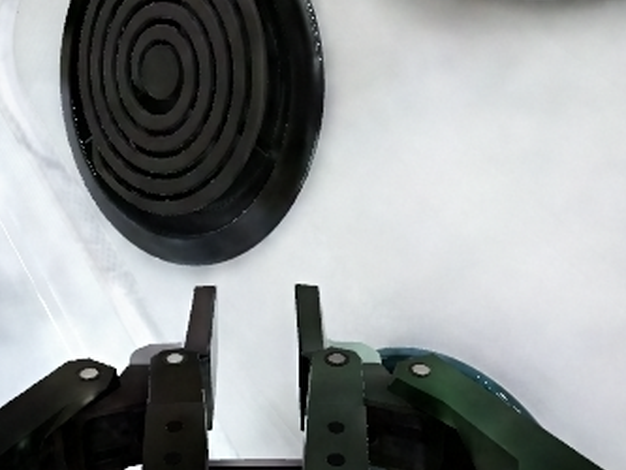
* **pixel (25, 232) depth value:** 0.480 metres
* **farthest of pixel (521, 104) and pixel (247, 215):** pixel (247, 215)
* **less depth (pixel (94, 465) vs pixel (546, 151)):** pixel (94, 465)
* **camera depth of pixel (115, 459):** 0.167 metres
